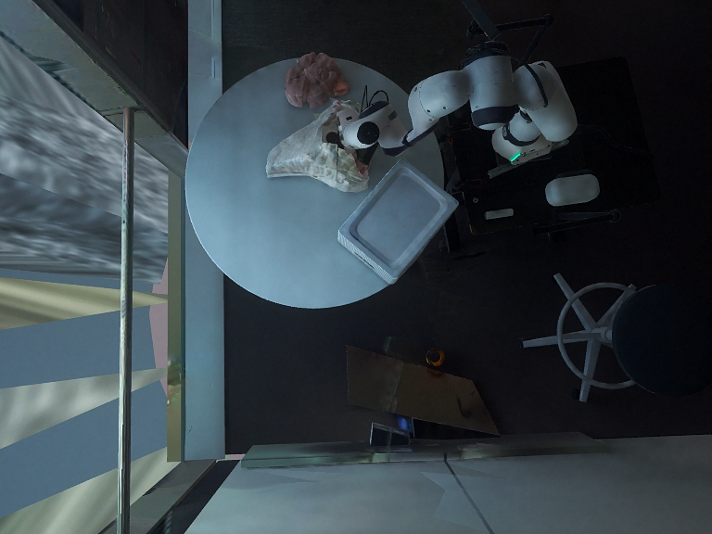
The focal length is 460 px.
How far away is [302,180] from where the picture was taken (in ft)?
5.893

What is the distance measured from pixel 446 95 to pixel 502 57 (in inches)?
6.44

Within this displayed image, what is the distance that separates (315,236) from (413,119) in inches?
24.72

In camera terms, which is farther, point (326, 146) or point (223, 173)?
point (223, 173)

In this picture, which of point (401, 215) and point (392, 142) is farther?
point (401, 215)

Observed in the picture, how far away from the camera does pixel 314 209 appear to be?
178.5 cm

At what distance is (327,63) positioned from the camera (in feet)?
5.816

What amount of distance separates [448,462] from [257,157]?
62.46 inches

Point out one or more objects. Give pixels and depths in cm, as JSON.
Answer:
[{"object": "white rounded box", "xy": [561, 190], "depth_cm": 171.1}, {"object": "storage box", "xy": [389, 206], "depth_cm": 162.9}]

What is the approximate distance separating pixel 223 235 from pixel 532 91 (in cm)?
116.8

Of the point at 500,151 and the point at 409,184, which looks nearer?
the point at 409,184

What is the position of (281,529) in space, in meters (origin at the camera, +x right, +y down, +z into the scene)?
(-0.244, 0.860, 1.518)

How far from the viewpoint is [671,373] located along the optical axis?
5.728 feet

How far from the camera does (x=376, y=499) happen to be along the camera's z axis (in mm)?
1738

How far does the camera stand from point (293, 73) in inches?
69.62

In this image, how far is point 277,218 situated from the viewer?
1.780m

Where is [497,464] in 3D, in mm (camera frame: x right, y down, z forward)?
(634, 884, 2082)

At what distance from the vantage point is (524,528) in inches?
57.41
